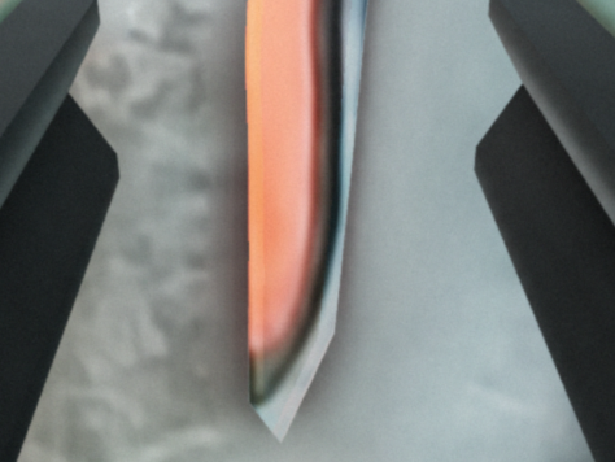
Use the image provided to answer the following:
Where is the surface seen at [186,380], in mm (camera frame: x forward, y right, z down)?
(172, -23, 29)

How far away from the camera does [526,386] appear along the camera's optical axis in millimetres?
173

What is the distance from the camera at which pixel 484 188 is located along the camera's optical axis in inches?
3.84

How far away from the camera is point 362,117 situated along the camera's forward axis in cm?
15.8

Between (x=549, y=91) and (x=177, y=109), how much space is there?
0.096 meters

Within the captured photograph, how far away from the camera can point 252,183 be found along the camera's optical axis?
150 mm

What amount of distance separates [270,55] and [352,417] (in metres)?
0.074

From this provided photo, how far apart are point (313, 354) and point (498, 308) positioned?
3.7 cm

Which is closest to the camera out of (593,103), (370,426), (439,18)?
(593,103)

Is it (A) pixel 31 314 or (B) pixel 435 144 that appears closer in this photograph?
(A) pixel 31 314

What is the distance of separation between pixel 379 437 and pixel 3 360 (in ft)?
0.396

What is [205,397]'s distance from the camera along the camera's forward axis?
173 mm

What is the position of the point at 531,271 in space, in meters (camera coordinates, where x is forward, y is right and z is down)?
(0.079, 0.020, 0.004)

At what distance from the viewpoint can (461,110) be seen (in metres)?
0.158

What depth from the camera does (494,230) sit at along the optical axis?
0.164m

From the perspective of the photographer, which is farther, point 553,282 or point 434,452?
point 434,452

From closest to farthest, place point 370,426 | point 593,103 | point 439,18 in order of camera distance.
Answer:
point 593,103, point 439,18, point 370,426

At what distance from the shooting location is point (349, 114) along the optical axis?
147mm

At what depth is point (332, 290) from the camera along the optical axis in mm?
155

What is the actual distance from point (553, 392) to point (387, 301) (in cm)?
3.8

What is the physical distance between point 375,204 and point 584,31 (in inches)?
3.34

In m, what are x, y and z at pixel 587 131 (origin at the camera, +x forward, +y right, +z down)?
(0.063, 0.020, -0.007)

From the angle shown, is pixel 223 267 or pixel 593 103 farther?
pixel 223 267
